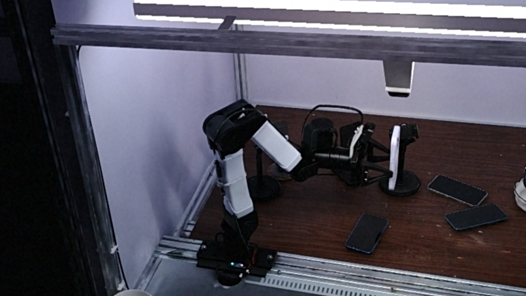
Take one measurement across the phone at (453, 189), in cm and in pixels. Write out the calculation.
Actual span ≈ 14.7 cm
Edge pixels: (432, 181), (482, 200)
Span in pixels = √((482 − 432)² + (200 − 181)²) = 53 px
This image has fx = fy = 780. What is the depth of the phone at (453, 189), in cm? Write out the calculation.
Depth = focal length × actual span / span in pixels = 780 × 14.7 / 53 = 216.3 cm
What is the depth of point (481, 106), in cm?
238.2
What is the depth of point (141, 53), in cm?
182.7
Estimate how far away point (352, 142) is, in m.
1.87
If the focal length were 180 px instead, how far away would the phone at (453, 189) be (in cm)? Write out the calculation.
Depth = focal length × actual span / span in pixels = 180 × 14.7 / 53 = 49.9 cm
